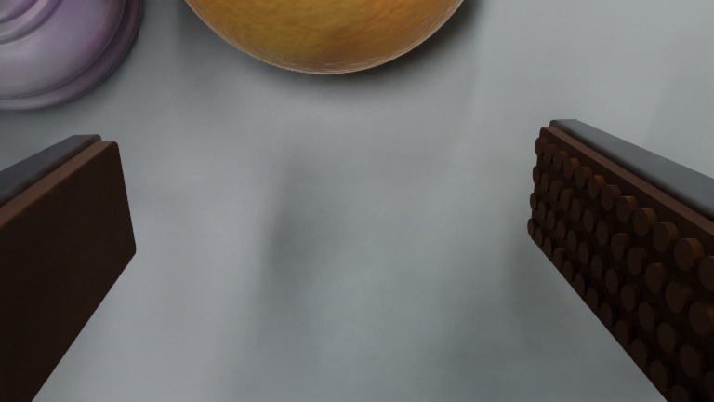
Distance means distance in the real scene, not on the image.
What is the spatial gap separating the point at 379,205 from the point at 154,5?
0.101m

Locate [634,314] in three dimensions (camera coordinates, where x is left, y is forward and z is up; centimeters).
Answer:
(-3.3, 6.7, -1.4)

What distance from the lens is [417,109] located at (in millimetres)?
188

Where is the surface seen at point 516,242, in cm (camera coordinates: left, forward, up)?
(-5.2, 18.3, -1.3)

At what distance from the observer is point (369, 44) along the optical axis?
0.151 m

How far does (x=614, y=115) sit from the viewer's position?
0.190 metres

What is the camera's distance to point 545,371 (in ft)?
0.585

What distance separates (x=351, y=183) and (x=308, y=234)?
22 millimetres

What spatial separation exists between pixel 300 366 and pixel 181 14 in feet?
0.401

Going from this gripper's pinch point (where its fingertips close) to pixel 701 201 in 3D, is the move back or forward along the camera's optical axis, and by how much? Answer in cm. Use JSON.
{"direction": "back", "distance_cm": 4.6}

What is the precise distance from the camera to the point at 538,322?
0.591 feet

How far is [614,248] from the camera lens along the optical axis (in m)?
0.069

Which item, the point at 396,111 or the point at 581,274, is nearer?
the point at 581,274

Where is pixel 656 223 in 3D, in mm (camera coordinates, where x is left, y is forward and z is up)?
(-33, 61, -2)

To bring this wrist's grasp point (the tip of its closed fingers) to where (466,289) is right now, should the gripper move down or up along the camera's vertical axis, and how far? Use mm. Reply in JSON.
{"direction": "down", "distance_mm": 34}

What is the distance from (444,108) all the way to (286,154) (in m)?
0.055

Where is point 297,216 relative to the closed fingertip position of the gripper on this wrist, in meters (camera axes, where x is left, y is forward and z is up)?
(0.014, 0.077, -0.010)

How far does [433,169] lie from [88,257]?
0.411 feet

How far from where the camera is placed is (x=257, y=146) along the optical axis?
184 millimetres

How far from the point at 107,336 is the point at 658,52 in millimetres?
205

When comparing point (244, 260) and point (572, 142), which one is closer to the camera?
point (572, 142)

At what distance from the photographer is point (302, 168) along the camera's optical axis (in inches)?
7.24

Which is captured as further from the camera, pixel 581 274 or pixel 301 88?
pixel 301 88

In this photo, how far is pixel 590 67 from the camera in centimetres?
19.2

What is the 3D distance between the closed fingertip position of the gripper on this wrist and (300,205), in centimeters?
7.9
